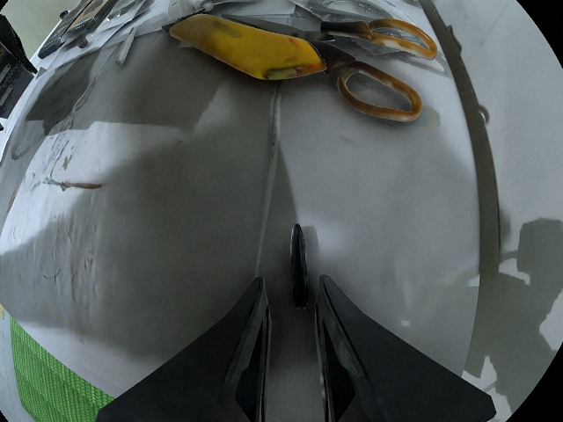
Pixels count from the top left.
Is the orange handled scissors located at (344,62) more than 5 centimeters from where the picture was taken?
Yes.
How far off is the bag located at (115,17) from whoever took this picture?
17.7 centimeters.
Depth estimate for the small grey tube located at (118,61), please.
14.7 centimeters.
What's the z-distance of the surface at (47,103) from the camera?
15.9 centimeters.
I'm wondering how far the bag located at (115,17) is from the orange handled scissors located at (344,62).
30.0 centimeters.
Which sits in front relative to the camera, the surface at (484,114) or the surface at (43,326)?
The surface at (43,326).
Give me the range from the camera to the surface at (311,158).
12.2 centimeters.
